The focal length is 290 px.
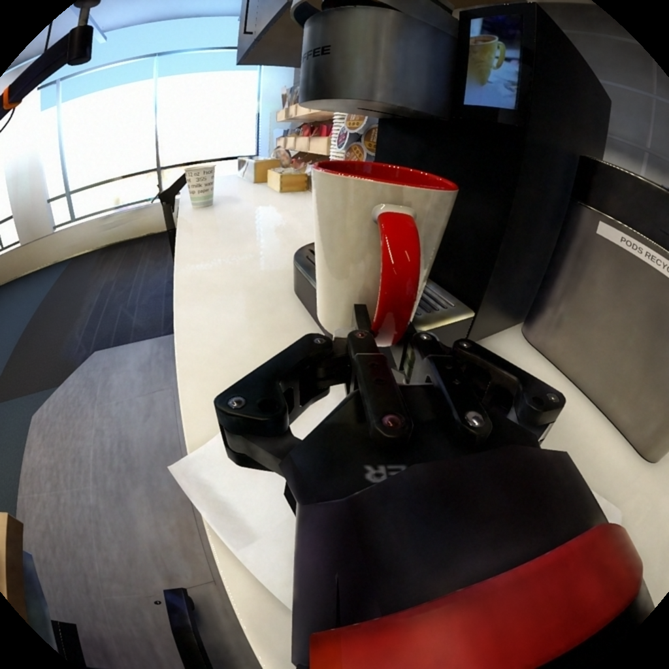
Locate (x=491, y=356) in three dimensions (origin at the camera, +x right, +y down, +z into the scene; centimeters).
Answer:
(7.0, 1.0, 11.6)

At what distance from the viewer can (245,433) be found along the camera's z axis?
3.22 inches

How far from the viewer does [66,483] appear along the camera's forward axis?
74.5 centimetres

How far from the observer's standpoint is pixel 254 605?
0.094 m

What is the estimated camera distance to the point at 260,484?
5.92 inches

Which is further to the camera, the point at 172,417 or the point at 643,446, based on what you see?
the point at 172,417

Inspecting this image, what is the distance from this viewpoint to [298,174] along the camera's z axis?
0.803m

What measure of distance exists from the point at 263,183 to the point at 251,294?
2.897ft

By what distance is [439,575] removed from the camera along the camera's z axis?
0.089 ft

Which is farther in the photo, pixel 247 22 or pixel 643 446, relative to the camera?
pixel 247 22

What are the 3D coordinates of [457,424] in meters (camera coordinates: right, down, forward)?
(0.035, 0.026, 0.075)

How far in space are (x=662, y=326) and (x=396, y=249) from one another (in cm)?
25.1

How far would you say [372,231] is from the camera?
140 mm

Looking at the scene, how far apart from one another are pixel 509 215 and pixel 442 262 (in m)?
0.090

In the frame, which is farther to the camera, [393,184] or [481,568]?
[393,184]

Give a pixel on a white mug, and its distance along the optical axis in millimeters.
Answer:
(402, 235), 117 millimeters

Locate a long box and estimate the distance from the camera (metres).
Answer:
(245,170), 1.053 metres

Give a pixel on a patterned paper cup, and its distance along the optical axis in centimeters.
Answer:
[202,197], 64.5 centimeters

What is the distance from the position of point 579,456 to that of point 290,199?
0.814 meters

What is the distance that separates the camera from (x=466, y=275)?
0.244 metres
